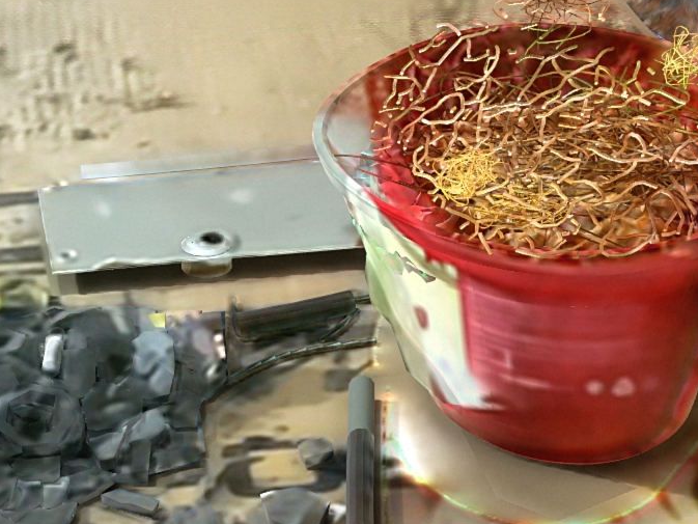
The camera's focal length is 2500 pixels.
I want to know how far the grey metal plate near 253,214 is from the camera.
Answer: It's roughly 97.9 centimeters from the lens.
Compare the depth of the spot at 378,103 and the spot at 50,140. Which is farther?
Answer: The spot at 50,140 is more distant.
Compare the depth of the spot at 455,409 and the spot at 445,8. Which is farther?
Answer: The spot at 445,8, I'd say.
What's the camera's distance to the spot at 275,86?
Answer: Somewhere near 111.2 centimeters.
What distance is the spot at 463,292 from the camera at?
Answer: Close to 79.1 centimeters.
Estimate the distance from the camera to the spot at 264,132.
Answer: About 106.9 centimeters.
